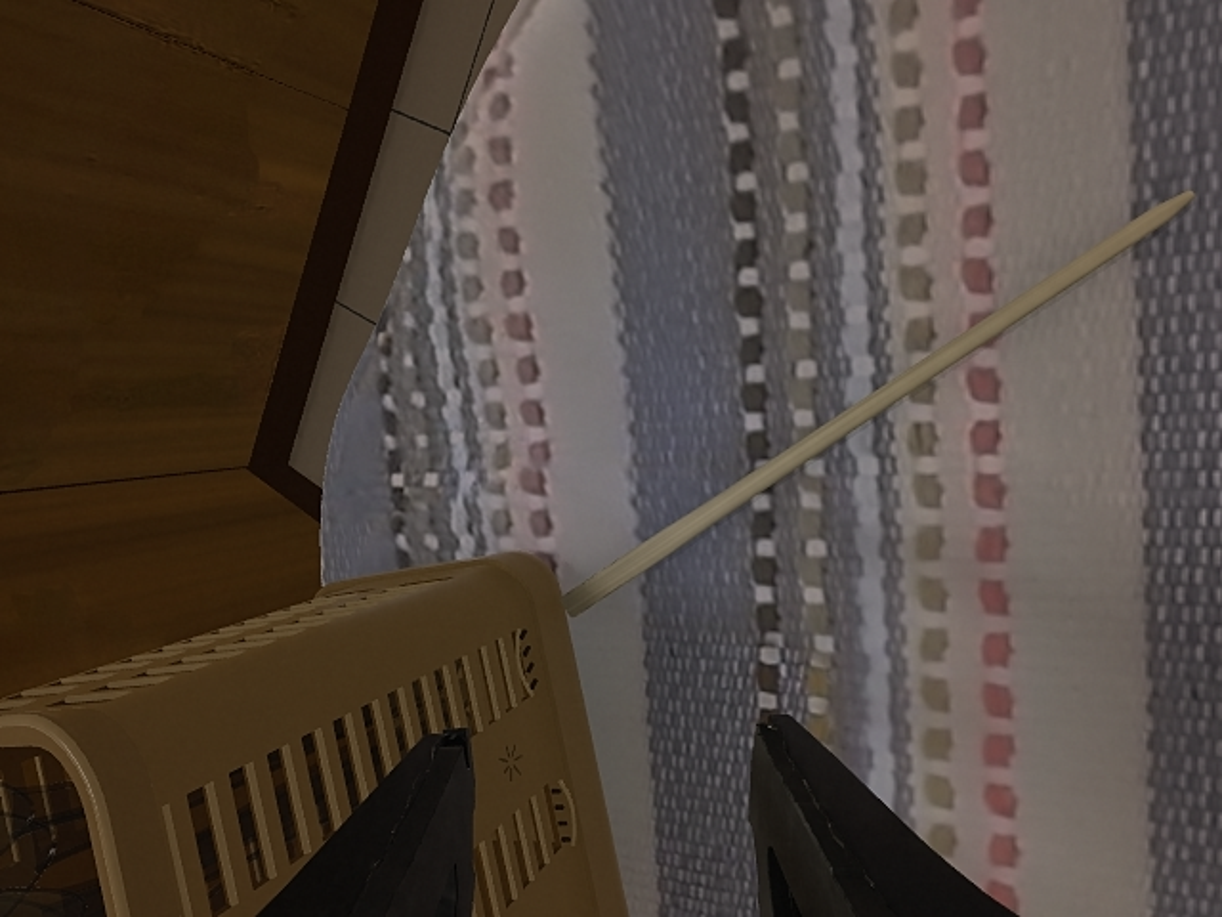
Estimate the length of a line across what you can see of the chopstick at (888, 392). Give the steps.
Real size: about 19.3 cm
Edges: (565, 609), (1191, 191)
Size in the image = sqrt((1191 - 565)^2 + (609 - 191)^2) = 753 px
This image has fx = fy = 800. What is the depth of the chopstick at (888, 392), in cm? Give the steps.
Depth = focal length * real size / size in the image = 800 * 19.3 / 753 = 20.5 cm
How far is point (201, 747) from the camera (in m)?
0.14
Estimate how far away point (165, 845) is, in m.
0.13
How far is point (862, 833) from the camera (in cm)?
6.5
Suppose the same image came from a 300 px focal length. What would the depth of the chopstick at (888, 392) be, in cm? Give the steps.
Depth = focal length * real size / size in the image = 300 * 19.3 / 753 = 7.7 cm
